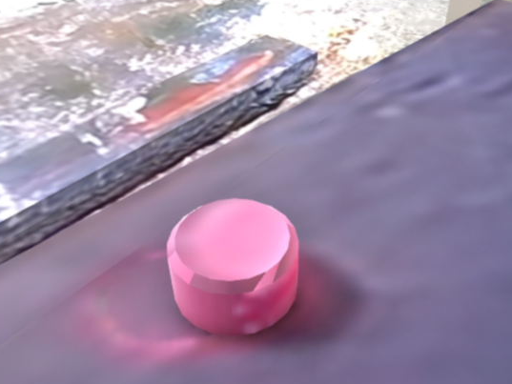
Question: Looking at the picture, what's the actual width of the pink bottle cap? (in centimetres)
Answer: 2.8 cm

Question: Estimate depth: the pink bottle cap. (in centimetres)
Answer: 12.3 cm

